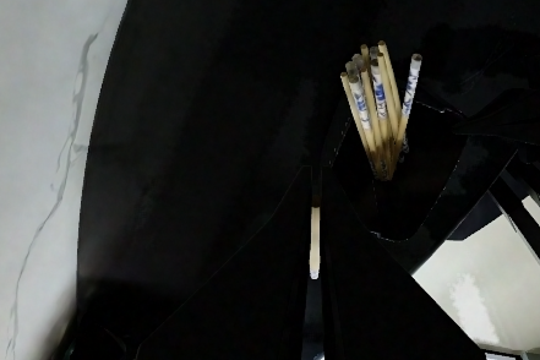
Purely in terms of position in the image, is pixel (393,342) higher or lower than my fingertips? In the image, pixel (393,342) appears lower than the fingertips.
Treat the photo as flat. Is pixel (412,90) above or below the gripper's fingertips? Pixel (412,90) appears above the gripper's fingertips in the photo.
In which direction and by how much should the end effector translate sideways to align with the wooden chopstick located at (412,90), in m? Close to 0.072 m right.
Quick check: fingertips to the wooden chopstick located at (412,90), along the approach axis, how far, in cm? Close to 14.7 cm.
